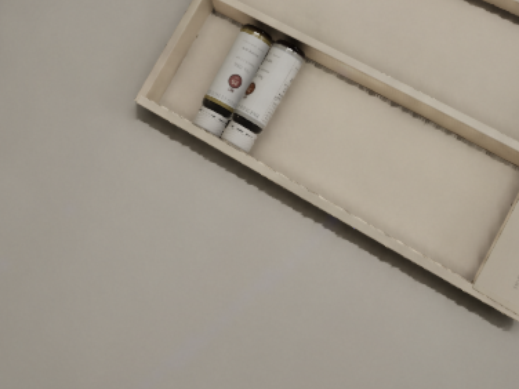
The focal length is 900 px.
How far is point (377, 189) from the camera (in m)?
0.59
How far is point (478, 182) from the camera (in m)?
0.58
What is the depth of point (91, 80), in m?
0.65
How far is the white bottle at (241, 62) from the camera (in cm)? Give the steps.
Physical size ≈ 6.4 cm
Opposite edges: (215, 111), (260, 29)
Apparent size = √((260 - 215)² + (111 - 29)²) = 94 px
Distance from the camera = focal length · physical size / apparent size = 900 · 6.4 / 94 = 61.3 cm
